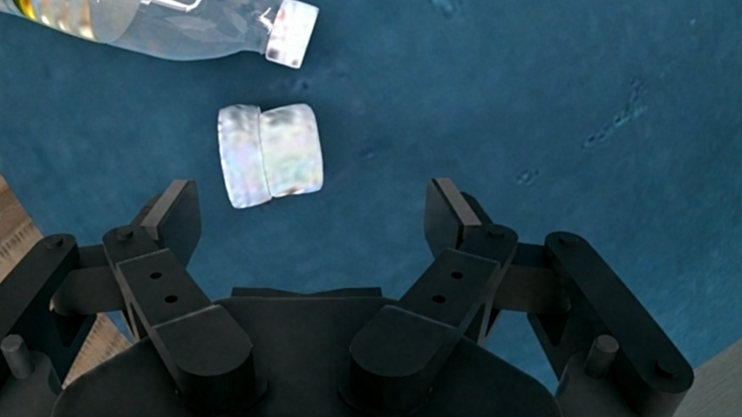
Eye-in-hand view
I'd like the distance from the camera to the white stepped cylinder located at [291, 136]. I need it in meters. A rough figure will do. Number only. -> 0.22
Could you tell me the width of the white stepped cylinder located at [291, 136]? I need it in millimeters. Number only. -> 28
